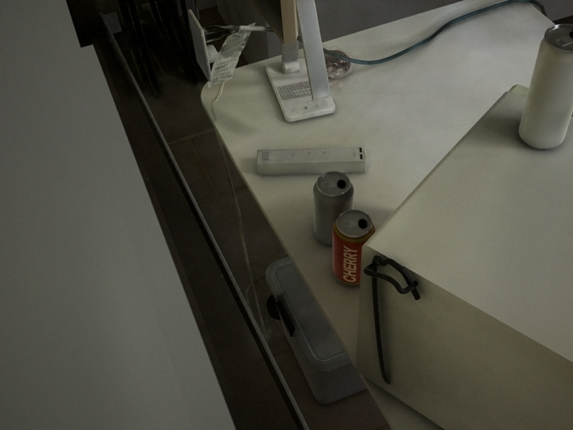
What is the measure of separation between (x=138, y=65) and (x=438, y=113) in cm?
146.1

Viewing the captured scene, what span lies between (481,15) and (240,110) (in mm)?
614

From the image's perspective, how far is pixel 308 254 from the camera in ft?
4.115

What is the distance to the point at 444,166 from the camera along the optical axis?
0.943 meters

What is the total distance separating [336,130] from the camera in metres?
1.455

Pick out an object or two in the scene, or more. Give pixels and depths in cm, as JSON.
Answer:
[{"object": "dark cable", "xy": [543, 8], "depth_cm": 173.7}, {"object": "desk lamp", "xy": [295, 77], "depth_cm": 154.4}, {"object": "white power strip", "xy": [356, 158], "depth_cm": 135.6}]

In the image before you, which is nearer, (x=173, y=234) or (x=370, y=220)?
(x=370, y=220)

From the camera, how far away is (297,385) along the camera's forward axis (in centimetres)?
190.3

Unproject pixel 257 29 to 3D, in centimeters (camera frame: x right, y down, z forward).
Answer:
(-5.2, -33.1, 133.4)

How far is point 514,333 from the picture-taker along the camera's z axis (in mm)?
786

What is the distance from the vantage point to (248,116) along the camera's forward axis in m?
1.494

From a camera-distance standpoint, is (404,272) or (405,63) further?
(405,63)

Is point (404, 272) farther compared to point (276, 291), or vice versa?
point (276, 291)

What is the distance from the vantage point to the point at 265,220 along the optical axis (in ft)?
7.507

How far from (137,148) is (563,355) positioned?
1.990m

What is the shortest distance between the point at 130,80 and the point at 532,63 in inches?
63.35

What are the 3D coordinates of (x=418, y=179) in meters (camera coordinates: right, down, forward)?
(0.240, -0.064, 1.357)

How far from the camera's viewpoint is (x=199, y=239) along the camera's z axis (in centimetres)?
225.2
